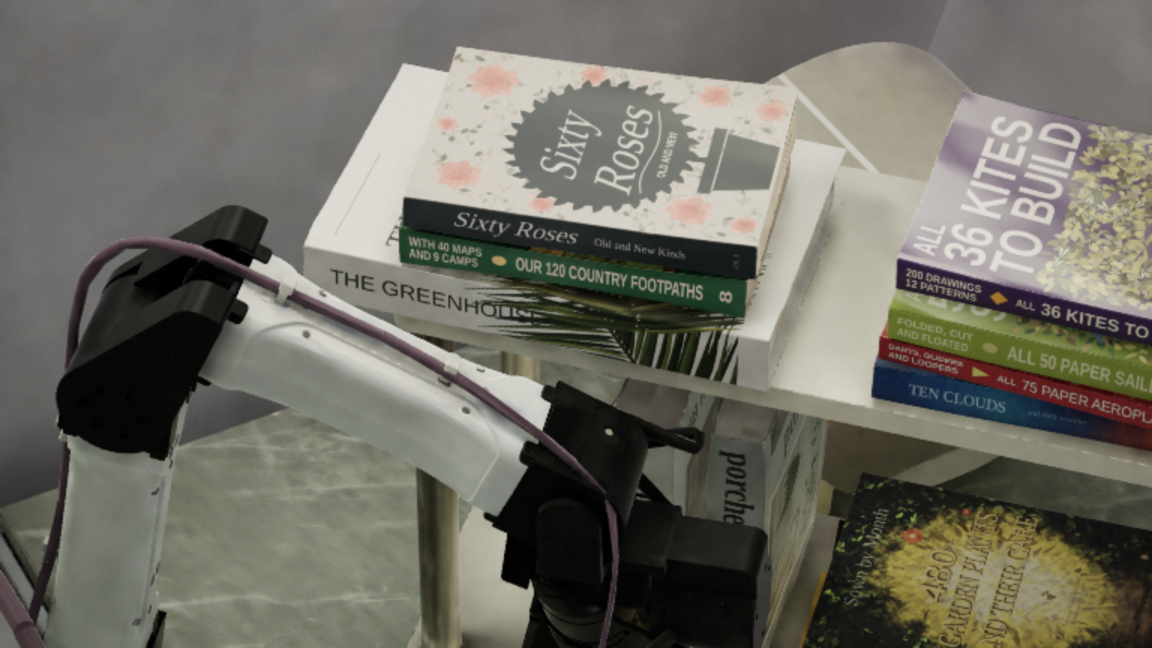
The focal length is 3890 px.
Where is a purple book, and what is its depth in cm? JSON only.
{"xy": [990, 245], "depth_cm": 208.1}
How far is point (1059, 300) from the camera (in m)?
2.056
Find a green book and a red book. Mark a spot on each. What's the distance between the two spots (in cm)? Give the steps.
Green book: pixel (1016, 351), depth ≈ 207.3 cm
Red book: pixel (1100, 407), depth ≈ 207.6 cm
Difference across the image ≈ 5.4 cm
Depth difference = 207.6 - 207.3 = 0.3 cm
Distance = sqrt(difference across the image^2 + depth difference^2) = sqrt(5.4^2 + 0.3^2) = 5.4 cm
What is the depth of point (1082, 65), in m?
2.628
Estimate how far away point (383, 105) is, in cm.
225.8
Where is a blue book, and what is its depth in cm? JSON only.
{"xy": [948, 392], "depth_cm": 210.8}
